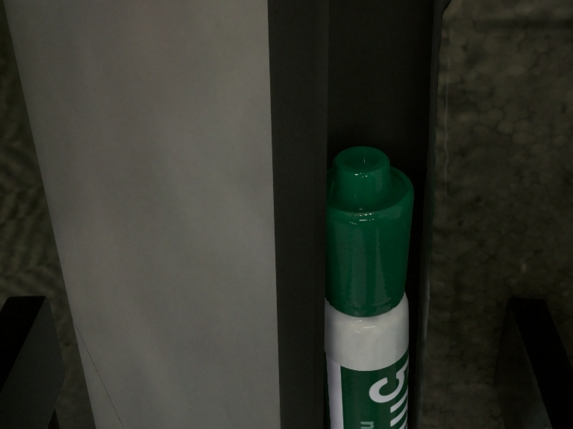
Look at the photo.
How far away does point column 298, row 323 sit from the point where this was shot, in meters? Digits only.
0.149

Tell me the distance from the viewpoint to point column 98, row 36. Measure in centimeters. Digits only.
56.8

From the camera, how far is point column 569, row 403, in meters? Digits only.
0.119

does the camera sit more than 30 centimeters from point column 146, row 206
yes

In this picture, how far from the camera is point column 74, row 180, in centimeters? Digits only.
84.2

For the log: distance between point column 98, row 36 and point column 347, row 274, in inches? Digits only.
18.8

